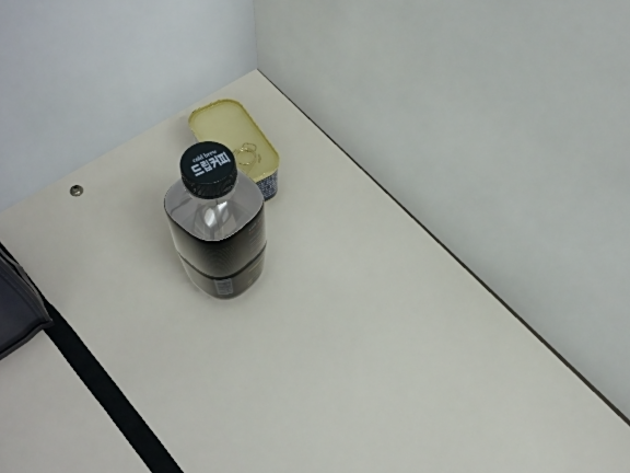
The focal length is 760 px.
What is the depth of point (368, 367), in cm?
65.5
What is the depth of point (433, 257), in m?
0.719
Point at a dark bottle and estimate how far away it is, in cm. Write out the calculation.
Position in the image: (206, 246)
Edge pixels: (174, 242), (266, 229)
Size in pixels = sqrt((266 - 174)^2 + (242 - 229)^2) = 93 px
Physical size: about 7.3 cm
Distance from the camera = focal length * physical size / size in pixels = 760 * 7.3 / 93 = 59.7 cm
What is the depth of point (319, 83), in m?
0.731
